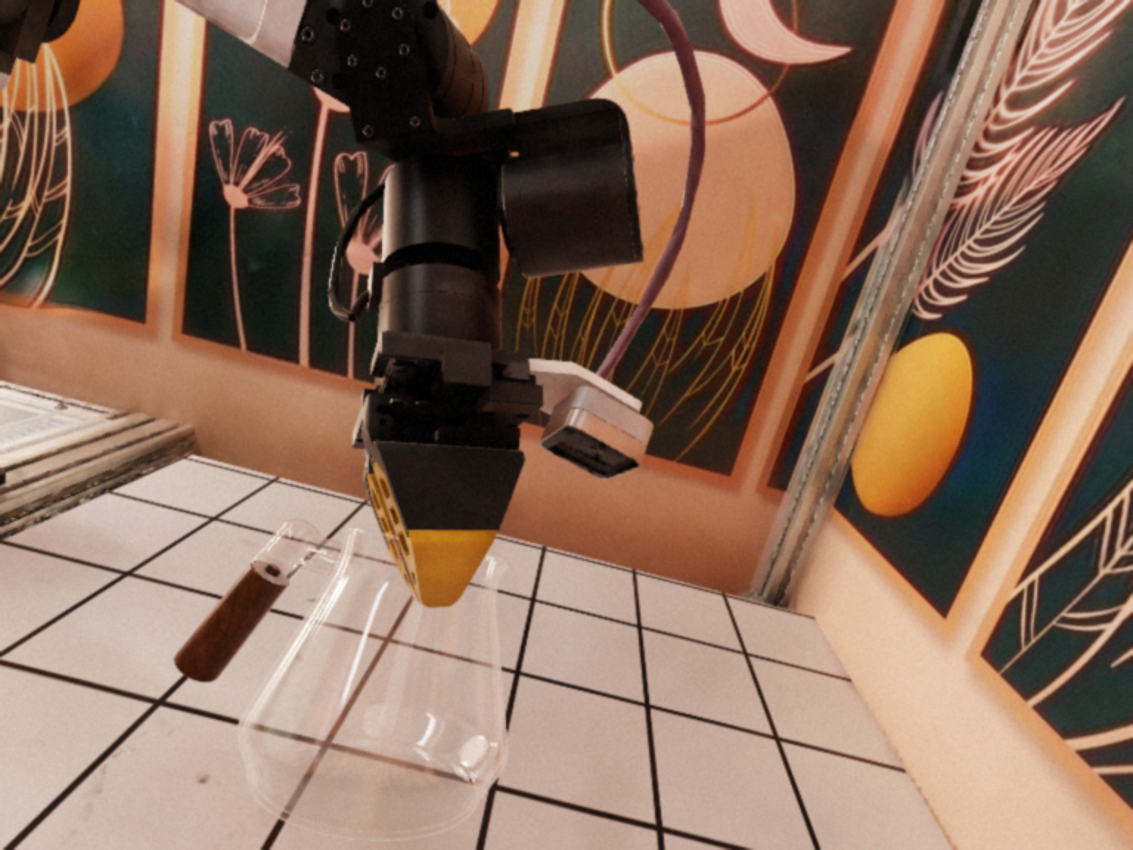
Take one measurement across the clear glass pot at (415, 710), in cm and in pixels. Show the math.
Actual size ≈ 15.7 cm
Edges: (174, 656), (504, 705)
Apparent size = √((504 − 174)² + (705 − 656)²) = 334 px
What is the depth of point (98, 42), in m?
0.601
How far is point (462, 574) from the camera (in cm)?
23.3
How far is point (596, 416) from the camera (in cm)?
26.4
